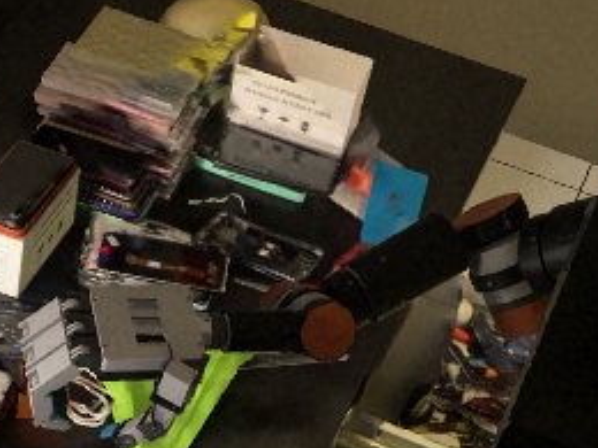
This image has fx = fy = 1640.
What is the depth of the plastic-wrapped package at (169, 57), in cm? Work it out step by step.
Actual size ≈ 19.3 cm
Endpoints: (85, 30), (216, 73)
Apparent size = √((216 - 85)² + (73 - 30)²) = 138 px
Distance = focal length × actual size / apparent size = 1640 × 19.3 / 138 = 229.4 cm
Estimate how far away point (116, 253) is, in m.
2.072
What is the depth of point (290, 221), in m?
2.200
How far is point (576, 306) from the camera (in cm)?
127.6
